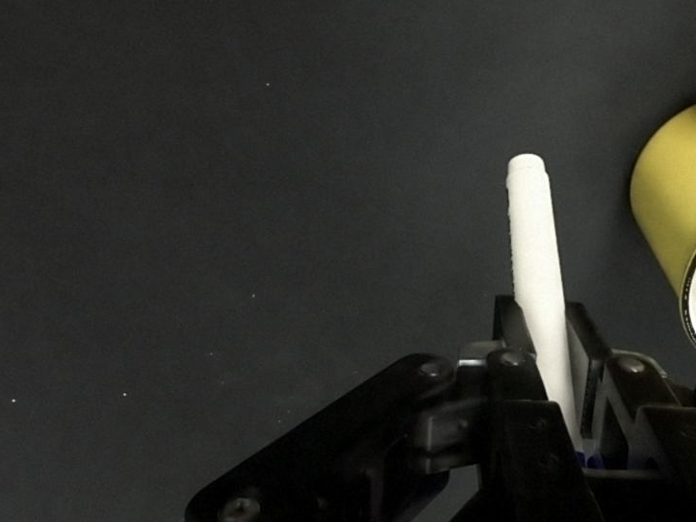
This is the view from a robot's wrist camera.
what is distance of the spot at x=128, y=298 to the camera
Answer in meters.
0.33
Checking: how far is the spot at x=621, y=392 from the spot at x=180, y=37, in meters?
0.22
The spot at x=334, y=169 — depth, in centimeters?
27
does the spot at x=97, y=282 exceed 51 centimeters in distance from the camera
no
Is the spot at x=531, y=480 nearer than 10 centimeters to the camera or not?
yes
